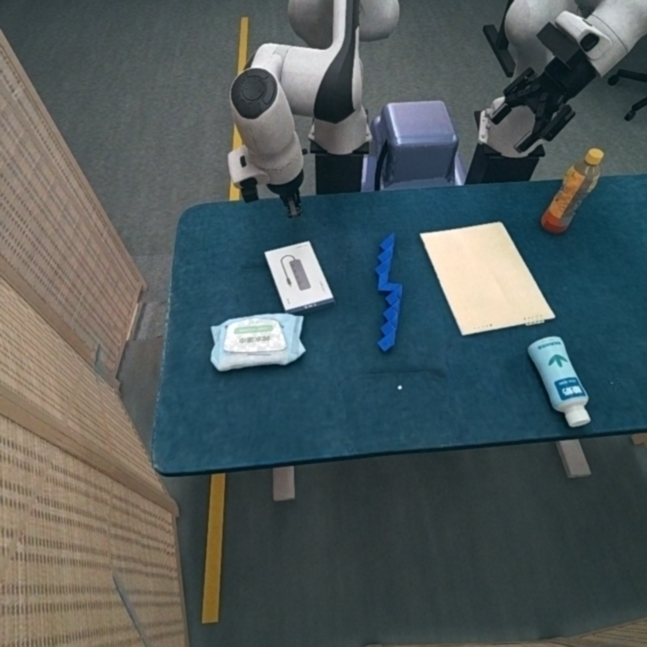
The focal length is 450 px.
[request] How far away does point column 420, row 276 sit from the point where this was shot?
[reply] 1.053 metres
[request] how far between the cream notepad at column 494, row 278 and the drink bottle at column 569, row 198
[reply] 0.248 metres
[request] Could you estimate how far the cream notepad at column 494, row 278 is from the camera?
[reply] 1.040 metres
